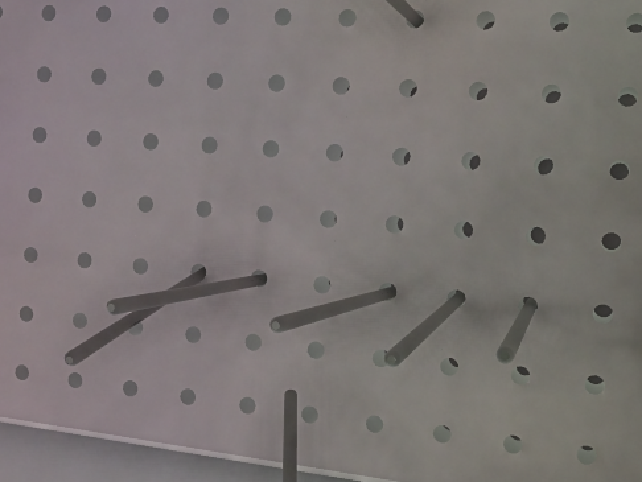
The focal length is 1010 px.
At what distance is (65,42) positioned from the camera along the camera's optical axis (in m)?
0.159

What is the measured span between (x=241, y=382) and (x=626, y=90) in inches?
2.74

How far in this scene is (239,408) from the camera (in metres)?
0.153

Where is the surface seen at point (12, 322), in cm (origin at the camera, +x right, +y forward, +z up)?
(-5.1, 16.3, -1.3)

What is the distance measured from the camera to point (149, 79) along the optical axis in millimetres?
156

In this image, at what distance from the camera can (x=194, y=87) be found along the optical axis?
153mm

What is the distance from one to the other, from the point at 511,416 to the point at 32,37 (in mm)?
95

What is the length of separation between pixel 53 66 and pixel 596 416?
0.098 metres

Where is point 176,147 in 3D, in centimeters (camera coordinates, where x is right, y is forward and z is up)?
(-2.2, 15.4, 1.4)

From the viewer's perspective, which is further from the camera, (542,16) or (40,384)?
(40,384)

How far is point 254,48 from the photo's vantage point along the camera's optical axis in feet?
0.494

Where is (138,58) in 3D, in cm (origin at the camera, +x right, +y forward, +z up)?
(-2.8, 15.6, 2.8)

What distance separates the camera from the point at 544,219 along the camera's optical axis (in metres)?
0.140

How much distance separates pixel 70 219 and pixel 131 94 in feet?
0.074

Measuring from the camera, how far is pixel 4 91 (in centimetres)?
16.2

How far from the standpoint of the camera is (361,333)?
147 millimetres

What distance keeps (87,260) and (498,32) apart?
74 millimetres

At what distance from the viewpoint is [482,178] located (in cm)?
14.2

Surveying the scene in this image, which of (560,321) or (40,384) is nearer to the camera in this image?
(560,321)
